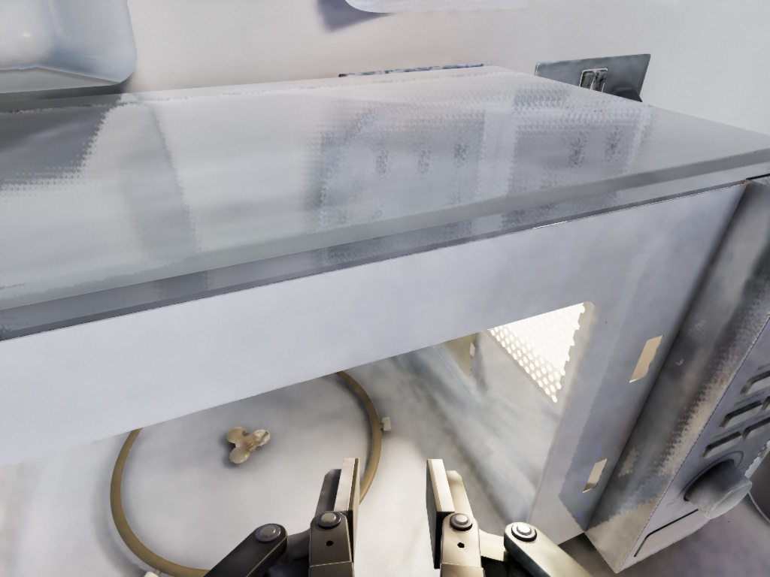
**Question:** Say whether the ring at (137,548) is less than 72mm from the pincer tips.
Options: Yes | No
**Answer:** No

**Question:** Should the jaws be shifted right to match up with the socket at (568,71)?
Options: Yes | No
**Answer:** Yes

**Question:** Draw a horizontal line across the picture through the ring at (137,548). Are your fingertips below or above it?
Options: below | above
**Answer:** above

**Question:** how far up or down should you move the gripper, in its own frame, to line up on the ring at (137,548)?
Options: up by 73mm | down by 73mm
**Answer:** down by 73mm

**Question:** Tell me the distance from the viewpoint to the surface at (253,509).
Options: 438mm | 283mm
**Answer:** 283mm

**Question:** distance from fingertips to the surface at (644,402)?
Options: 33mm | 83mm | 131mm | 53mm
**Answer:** 131mm

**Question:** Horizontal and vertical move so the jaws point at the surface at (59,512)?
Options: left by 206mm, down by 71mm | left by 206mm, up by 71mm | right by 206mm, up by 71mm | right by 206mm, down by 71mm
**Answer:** left by 206mm, down by 71mm

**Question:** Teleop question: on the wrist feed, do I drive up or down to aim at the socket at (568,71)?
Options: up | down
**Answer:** up

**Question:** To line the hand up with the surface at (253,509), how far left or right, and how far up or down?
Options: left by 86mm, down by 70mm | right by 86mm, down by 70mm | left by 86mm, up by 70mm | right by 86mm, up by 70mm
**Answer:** left by 86mm, down by 70mm

